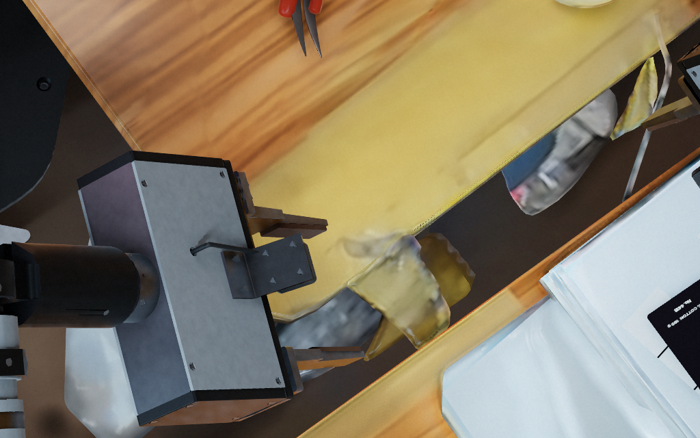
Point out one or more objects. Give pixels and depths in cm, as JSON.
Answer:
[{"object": "thread snips", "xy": [283, 11], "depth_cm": 157.1}]

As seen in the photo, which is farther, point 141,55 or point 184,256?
point 141,55

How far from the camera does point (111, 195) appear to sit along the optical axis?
1.27m

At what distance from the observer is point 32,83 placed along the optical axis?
2.00 metres

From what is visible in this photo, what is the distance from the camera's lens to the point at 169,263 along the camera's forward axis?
49.47 inches

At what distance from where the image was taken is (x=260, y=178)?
155.0 centimetres

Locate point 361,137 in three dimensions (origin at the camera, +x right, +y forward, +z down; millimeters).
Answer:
(7, 1568, -54)

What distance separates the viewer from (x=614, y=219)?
1.58 metres

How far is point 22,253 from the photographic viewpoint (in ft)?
3.88

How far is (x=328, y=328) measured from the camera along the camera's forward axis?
68.26 inches

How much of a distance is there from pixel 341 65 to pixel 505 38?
11.5 cm

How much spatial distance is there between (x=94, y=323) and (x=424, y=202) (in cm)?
39.3

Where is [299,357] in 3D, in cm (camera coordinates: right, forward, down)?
(-2.9, 132.8, 7.8)

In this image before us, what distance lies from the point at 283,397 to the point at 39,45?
0.80 metres

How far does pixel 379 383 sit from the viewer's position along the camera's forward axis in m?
1.53

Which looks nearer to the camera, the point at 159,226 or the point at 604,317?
the point at 159,226

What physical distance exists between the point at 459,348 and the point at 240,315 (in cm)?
28.9
